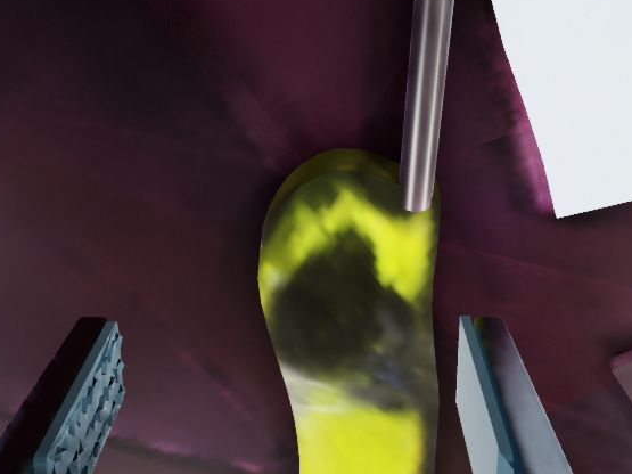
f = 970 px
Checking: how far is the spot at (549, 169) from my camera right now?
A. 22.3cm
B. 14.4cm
A
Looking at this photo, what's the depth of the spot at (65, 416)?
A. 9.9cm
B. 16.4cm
B
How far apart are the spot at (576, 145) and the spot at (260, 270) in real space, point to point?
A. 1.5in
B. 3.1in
B
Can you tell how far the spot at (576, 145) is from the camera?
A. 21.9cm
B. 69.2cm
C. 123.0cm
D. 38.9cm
A
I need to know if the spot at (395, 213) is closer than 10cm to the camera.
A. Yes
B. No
B
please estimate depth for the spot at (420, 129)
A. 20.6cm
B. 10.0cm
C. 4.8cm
A
